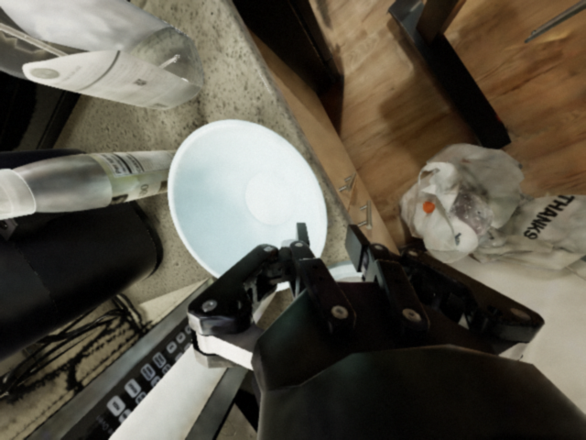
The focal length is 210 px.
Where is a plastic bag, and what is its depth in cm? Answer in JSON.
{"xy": [444, 202], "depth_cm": 66.6}
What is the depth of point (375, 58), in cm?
87.9
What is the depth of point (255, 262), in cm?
10.6
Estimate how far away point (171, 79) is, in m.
0.224
